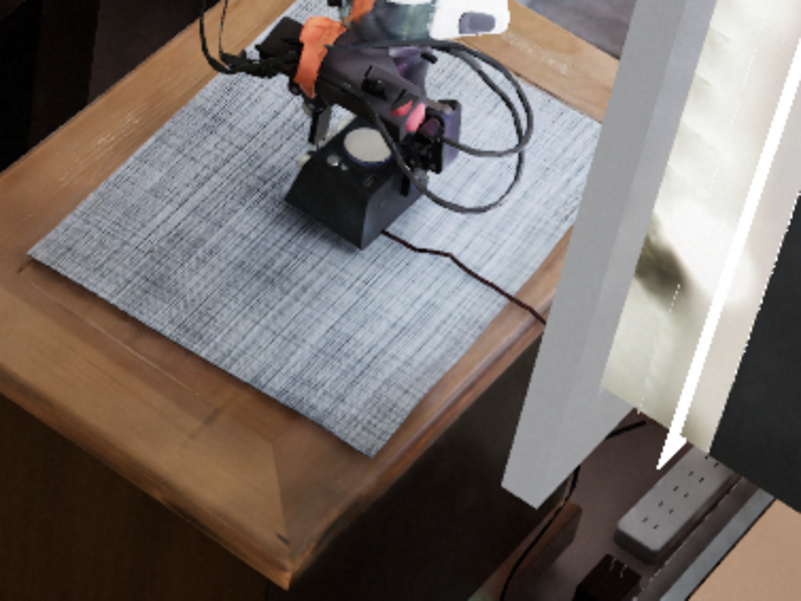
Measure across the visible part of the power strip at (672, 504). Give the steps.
Physical size ≈ 5.6 cm
Edges: (654, 486), (692, 524)
Size in pixels = √((692 - 654)² + (524 - 486)²) = 54 px
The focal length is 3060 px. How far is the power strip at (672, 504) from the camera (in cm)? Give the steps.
Depth = focal length · physical size / size in pixels = 3060 · 5.6 / 54 = 317.3 cm
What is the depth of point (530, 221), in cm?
255.3
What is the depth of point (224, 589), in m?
2.423
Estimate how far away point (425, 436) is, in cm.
238.5
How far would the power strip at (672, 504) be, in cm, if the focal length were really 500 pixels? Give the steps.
Depth = focal length · physical size / size in pixels = 500 · 5.6 / 54 = 51.9 cm
